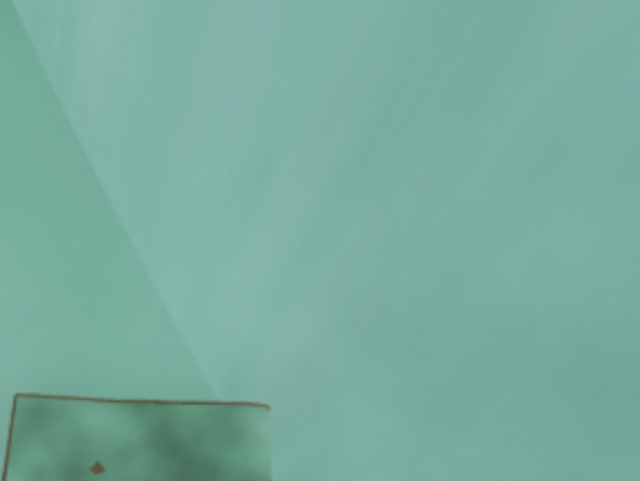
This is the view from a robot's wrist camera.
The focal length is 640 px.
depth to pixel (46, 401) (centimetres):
11.8
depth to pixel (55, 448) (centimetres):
11.3
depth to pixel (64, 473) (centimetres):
11.1
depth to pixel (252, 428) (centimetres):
12.4
